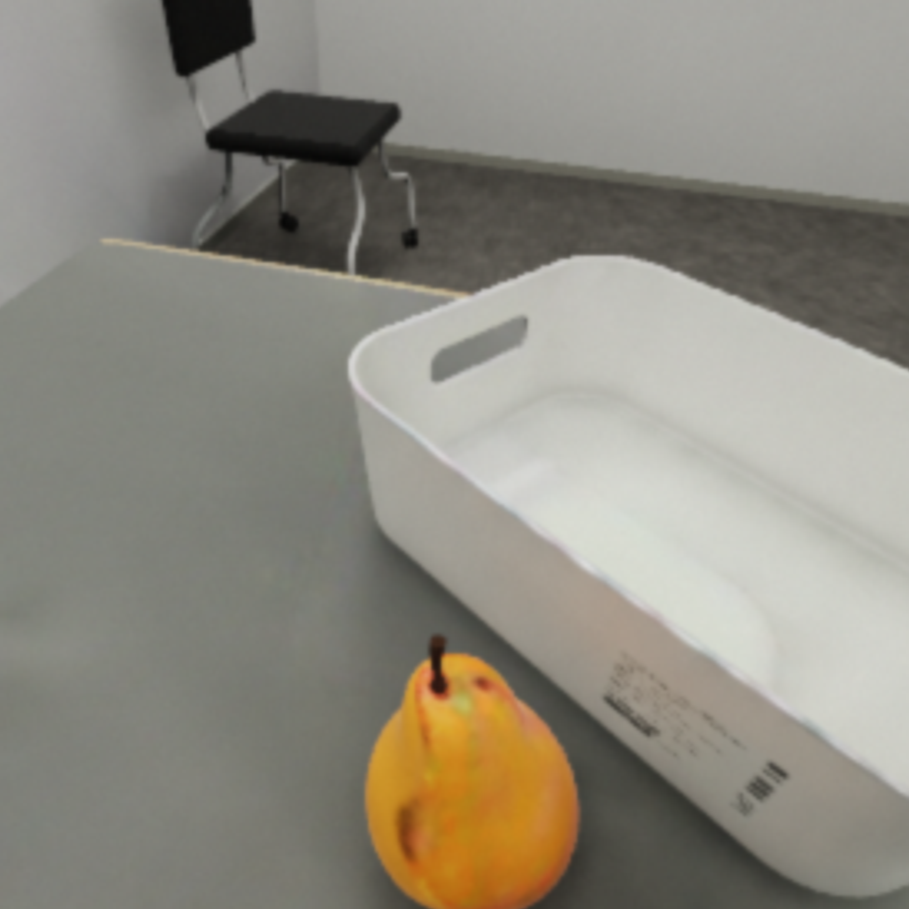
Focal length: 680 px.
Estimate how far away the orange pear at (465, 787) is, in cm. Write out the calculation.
Actual size ≈ 6.8 cm
Opposite edges: (378, 741), (573, 845)
Size in the image = √((573 − 378)² + (845 − 741)²) = 221 px
Distance from the camera = focal length × actual size / size in the image = 680 × 6.8 / 221 = 20.9 cm
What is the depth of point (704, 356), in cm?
38.0
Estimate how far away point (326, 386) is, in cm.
44.3
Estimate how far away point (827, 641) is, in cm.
31.1
